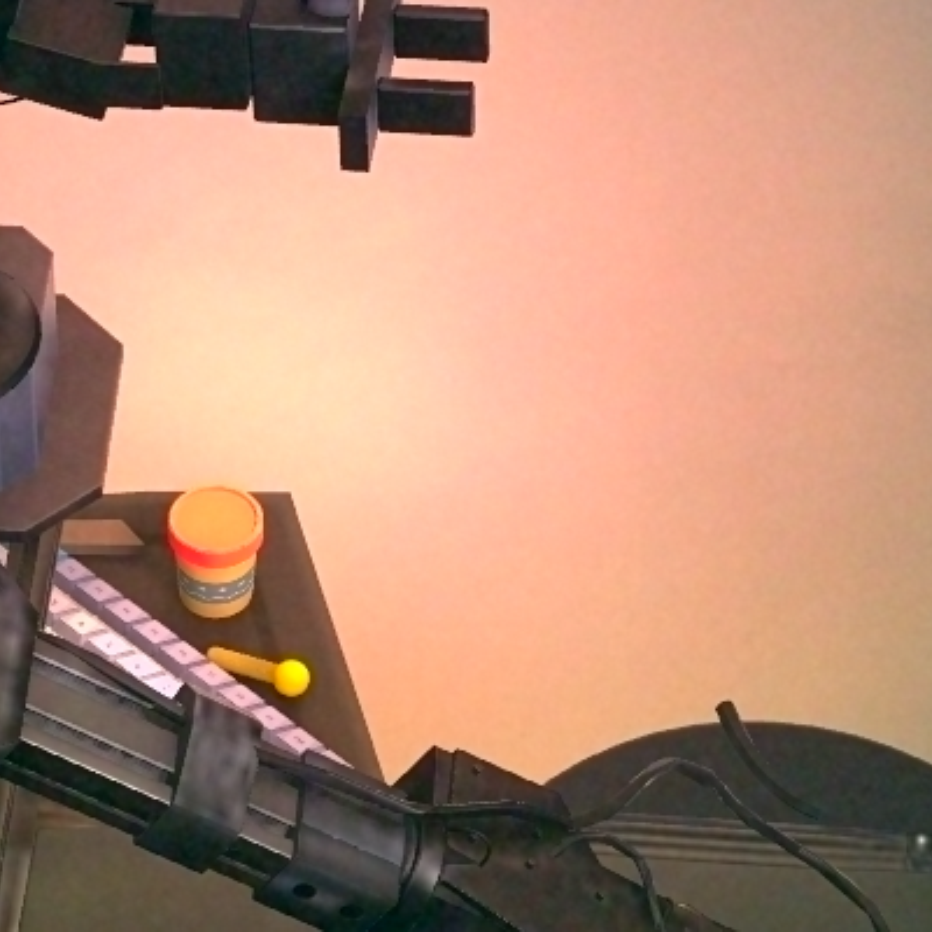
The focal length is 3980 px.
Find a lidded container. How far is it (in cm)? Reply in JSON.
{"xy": [213, 537], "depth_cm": 188.9}
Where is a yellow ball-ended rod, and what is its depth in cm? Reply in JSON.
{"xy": [236, 662], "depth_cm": 188.8}
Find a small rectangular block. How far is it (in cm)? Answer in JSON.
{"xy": [106, 541], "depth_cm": 194.5}
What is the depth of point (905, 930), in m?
1.66
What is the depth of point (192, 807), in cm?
117.4
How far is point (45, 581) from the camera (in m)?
1.77
